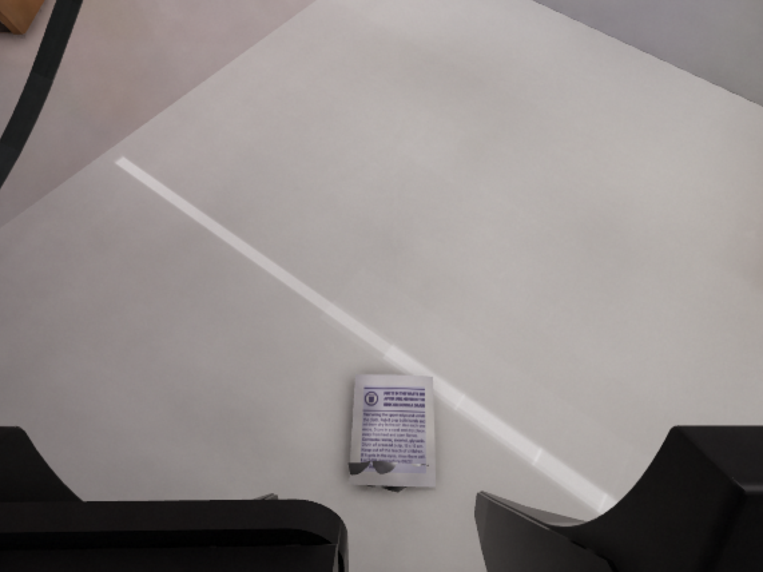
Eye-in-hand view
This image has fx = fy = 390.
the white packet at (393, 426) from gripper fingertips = 6.2 cm.
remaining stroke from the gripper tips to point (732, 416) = 7.0 cm.
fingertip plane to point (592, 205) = 17.2 cm.
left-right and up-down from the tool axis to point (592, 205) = 15.0 cm to the right, then 7.9 cm up.
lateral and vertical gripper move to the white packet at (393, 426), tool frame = 0.5 cm to the right, then 1.7 cm down.
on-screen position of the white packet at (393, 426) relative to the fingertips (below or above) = Above.
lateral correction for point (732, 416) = Right.
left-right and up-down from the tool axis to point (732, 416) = 20.1 cm to the right, then 2.6 cm down.
